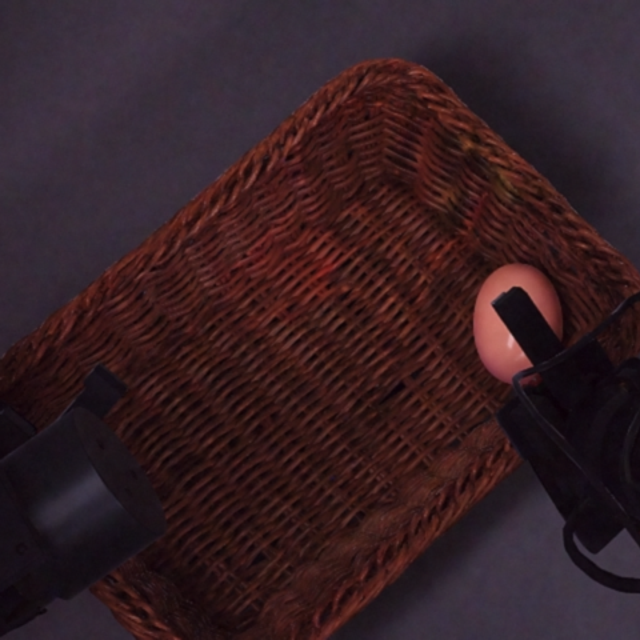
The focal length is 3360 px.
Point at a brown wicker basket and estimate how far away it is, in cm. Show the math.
Location: (143, 351)
Endpoints: (179, 210), (447, 530)
Apparent span = sqrt((447 - 179)^2 + (530 - 210)^2) = 417 px
True span: about 19.8 cm
Depth = focal length * true span / apparent span = 3360 * 19.8 / 417 = 159.5 cm
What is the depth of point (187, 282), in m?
1.583
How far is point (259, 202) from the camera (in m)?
1.590
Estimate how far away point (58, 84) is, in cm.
167.9
